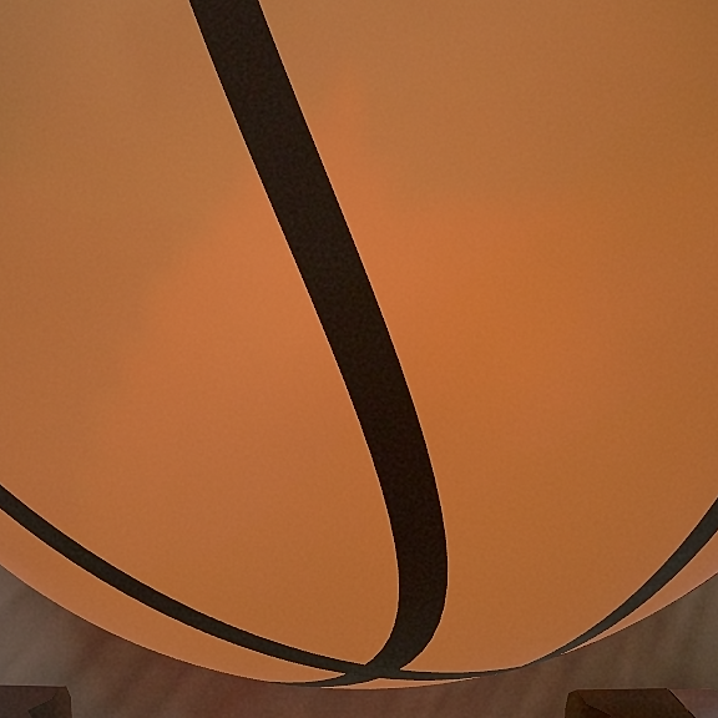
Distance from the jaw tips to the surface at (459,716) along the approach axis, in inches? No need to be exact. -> I'd say 1 in.
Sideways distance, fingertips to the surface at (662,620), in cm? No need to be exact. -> Just about 5 cm to the right.
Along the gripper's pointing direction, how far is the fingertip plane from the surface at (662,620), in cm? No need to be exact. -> Still 3 cm.
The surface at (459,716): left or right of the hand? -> My answer: right.
